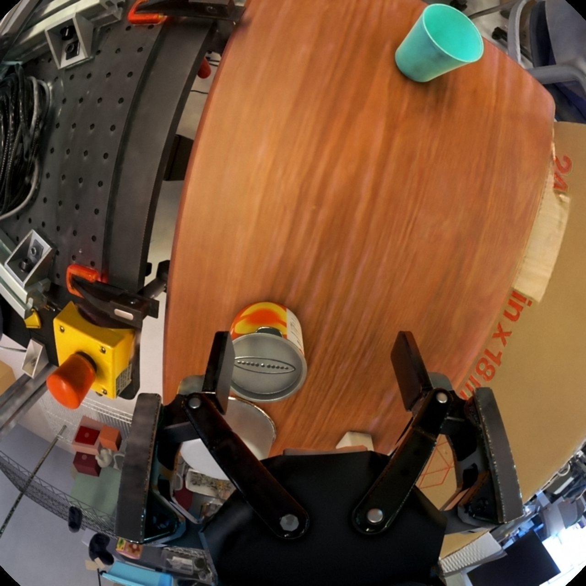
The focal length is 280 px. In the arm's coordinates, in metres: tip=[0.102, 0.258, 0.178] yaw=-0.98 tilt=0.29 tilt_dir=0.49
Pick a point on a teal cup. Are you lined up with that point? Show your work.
Teal cup: pixel (449, 34)
Where the gripper would land: (303, 277)
Gap right in the image ≈ 0.107 m
Gap up in the image ≈ 0.212 m
Image right, in the arm's axes = (cos(yaw), sin(yaw)) = (cos(-0.98), sin(-0.98)) = (0.557, -0.830)
Image up, in the arm's axes = (-sin(yaw), cos(yaw)) = (0.830, 0.557)
Move = gap right × image right + gap up × image up = 0.107 × (0.557, -0.830) + 0.212 × (0.830, 0.557) = (0.236, 0.029) m
New position = tip + move = (0.102, 0.258) + (0.236, 0.029) = (0.338, 0.287) m
Distance to move = √(0.236² + 0.029²) = 0.238 m
Lined up (within 0.02 m)? 0.238 ≥ 0.02, so no
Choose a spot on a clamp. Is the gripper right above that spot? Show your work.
Clamp: pixel (129, 307)
Where the gripper would land: (303, 277)
Gap right in the image ≈ -0.142 m
Gap up in the image ≈ -0.011 m
Image right, in the arm's axes = (cos(yaw), sin(yaw)) = (cos(-0.98), sin(-0.98)) = (0.557, -0.830)
Image up, in the arm's axes = (-sin(yaw), cos(yaw)) = (0.830, 0.557)
Move = gap right × image right + gap up × image up = -0.142 × (0.557, -0.830) + (-0.011) × (0.830, 0.557) = (-0.088, 0.112) m
New position = tip + move = (0.102, 0.258) + (-0.088, 0.112) = (0.014, 0.370) m
Distance to move = √((-0.088)² + 0.112²) = 0.142 m
Lined up (within 0.02 m)? 0.142 ≥ 0.02, so no
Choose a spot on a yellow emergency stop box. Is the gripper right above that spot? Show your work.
Yellow emergency stop box: pixel (98, 360)
Where the gripper would land: (303, 277)
Gap right in the image ≈ -0.185 m
Gap up in the image ≈ -0.059 m
Image right, in the arm's axes = (cos(yaw), sin(yaw)) = (cos(-0.98), sin(-0.98)) = (0.557, -0.830)
Image up, in the arm's axes = (-sin(yaw), cos(yaw)) = (0.830, 0.557)
Move = gap right × image right + gap up × image up = -0.185 × (0.557, -0.830) + (-0.059) × (0.830, 0.557) = (-0.152, 0.121) m
New position = tip + move = (0.102, 0.258) + (-0.152, 0.121) = (-0.050, 0.379) m
Distance to move = √((-0.152)² + 0.121²) = 0.194 m
Lined up (within 0.02 m)? 0.194 ≥ 0.02, so no
